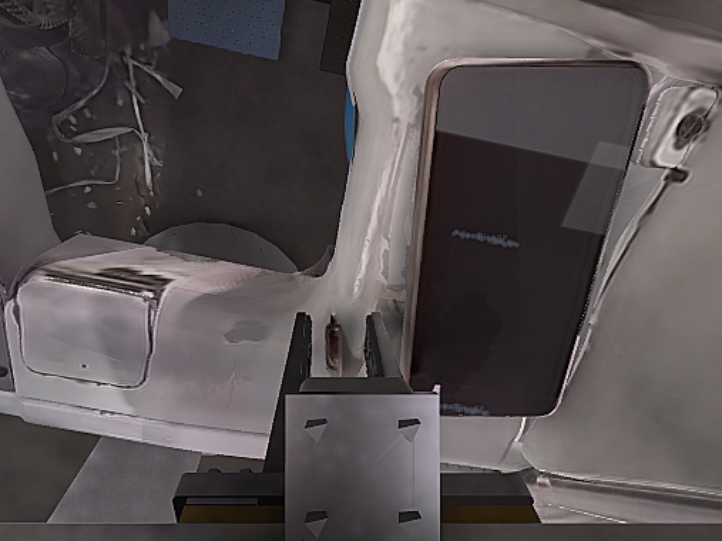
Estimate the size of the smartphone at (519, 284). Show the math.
Actual size ≈ 16.3 cm
Edge pixels: (507, 416), (540, 58)
Size in the image = √((540 - 507)² + (416 - 58)²) = 360 px
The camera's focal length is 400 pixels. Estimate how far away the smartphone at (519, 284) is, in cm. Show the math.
Distance = focal length · actual size / size in the image = 400 · 16.3 / 360 = 18.1 cm
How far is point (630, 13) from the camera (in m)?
0.121
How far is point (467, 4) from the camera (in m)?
0.146
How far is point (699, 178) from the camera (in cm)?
15.4
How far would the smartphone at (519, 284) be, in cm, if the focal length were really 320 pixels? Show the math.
Distance = focal length · actual size / size in the image = 320 · 16.3 / 360 = 14.5 cm
